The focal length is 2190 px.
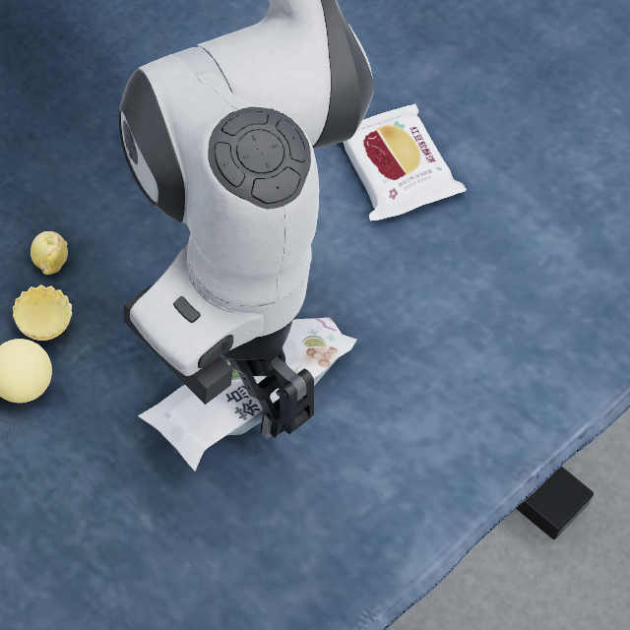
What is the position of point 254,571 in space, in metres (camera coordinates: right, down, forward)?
(-0.047, 0.199, 1.700)

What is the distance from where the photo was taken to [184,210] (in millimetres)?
1513

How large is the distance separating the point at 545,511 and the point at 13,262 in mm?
942

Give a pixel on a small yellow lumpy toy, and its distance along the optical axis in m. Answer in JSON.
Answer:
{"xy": [48, 244], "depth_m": 1.796}

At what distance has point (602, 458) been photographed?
2.63 metres

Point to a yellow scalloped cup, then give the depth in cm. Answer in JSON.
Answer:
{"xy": [45, 321], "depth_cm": 179.3}

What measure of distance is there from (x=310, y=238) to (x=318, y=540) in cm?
31.4

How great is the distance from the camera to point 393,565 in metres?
1.71

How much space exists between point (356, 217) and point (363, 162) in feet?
0.15

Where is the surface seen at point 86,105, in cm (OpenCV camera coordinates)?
(-19.8, -18.1, 190.3)

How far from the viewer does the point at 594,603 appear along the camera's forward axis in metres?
2.54

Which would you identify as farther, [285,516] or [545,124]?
[545,124]

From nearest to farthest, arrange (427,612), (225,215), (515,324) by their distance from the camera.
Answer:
(225,215), (515,324), (427,612)

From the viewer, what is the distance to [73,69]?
192.1cm

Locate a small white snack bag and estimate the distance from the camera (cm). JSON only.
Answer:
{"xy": [406, 175], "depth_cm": 186.7}

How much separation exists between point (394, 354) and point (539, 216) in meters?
0.19

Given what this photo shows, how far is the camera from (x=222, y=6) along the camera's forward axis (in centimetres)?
196.9

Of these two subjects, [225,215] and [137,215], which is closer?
[225,215]

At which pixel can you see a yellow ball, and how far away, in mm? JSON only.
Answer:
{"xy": [34, 371], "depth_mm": 1720}

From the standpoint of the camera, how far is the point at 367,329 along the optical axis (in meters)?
1.82

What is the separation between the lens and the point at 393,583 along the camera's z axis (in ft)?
5.59
